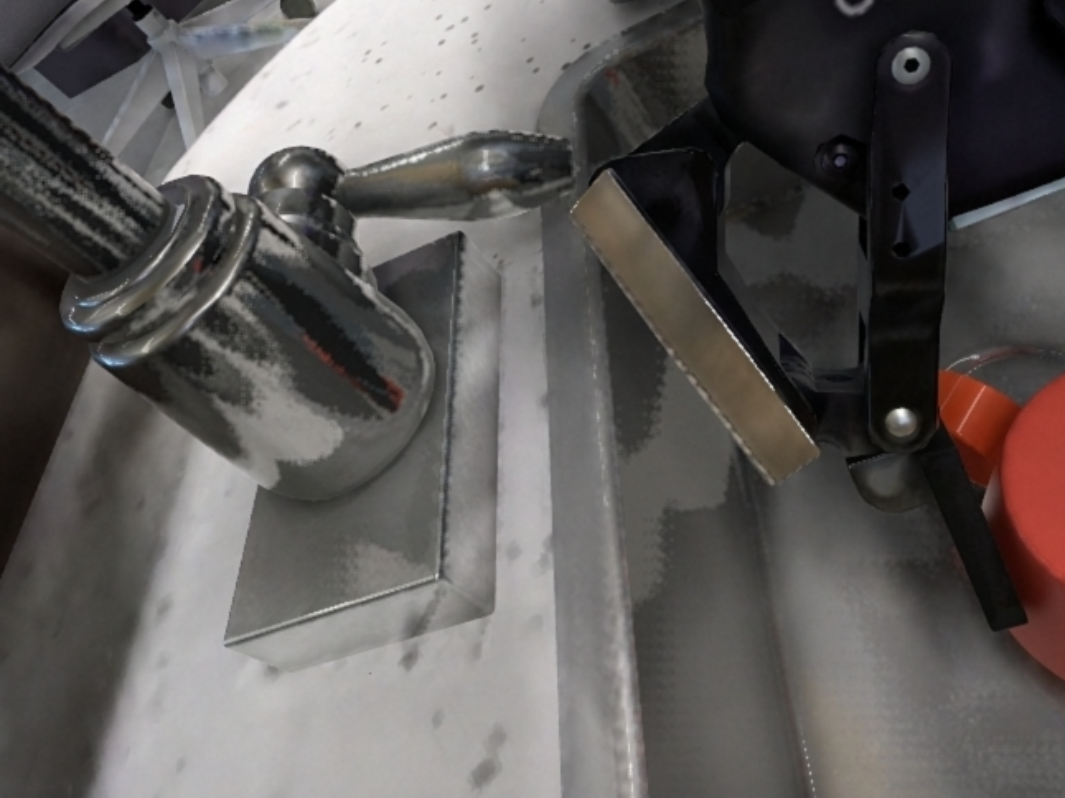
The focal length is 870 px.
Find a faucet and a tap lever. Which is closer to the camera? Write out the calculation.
Faucet: pixel (66, 190), depth ~ 13.1 cm
Tap lever: pixel (477, 178), depth ~ 19.4 cm
Comparison: 13.1 < 19.4
Closer to the camera: faucet
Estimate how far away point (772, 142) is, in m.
0.140
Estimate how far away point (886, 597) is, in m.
0.202
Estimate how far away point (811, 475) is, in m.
0.228
